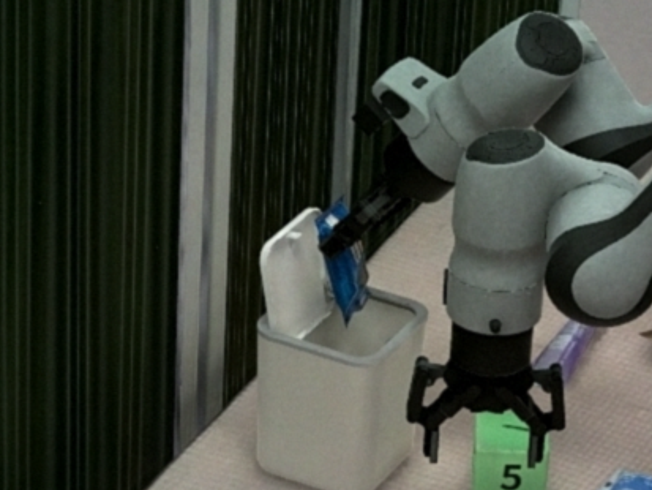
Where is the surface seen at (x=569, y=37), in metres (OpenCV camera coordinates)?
(0.226, -0.193, 3.330)

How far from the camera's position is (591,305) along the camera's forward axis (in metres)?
3.125

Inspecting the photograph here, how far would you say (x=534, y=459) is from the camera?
3.341m

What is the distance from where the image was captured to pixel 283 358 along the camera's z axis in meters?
3.539

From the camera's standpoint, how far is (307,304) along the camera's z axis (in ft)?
11.828

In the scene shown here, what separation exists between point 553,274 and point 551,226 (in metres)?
0.066

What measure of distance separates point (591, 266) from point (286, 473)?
60.0 cm

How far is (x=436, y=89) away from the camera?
338.9 centimetres

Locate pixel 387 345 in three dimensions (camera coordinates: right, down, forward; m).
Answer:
(0.061, 0.099, 3.528)

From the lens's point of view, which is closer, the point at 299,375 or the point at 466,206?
the point at 466,206

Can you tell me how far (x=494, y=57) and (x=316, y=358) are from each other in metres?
0.386

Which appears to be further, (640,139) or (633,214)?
(640,139)

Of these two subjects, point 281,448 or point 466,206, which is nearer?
point 466,206

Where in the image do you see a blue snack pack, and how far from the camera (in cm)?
(351, 283), 351.8 cm

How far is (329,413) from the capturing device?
3.542 metres

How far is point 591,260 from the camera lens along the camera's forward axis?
10.206 ft

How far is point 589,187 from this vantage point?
10.468 feet

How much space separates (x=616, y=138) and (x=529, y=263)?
0.673 ft
